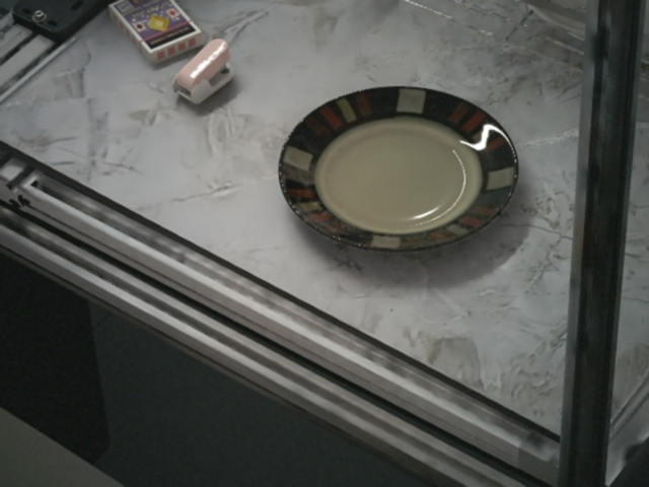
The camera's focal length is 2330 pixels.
Give me the longest visible dimension of the pink mini stapler. (Unit: metres)
Answer: approx. 0.07 m
Give the 3D distance separating the plate located at x=416, y=142 and the purple card box located at x=169, y=26. (Unit: metres)
Answer: approx. 0.30 m
From this photo, how wide is the pink mini stapler (metres)?
Answer: approx. 0.04 m
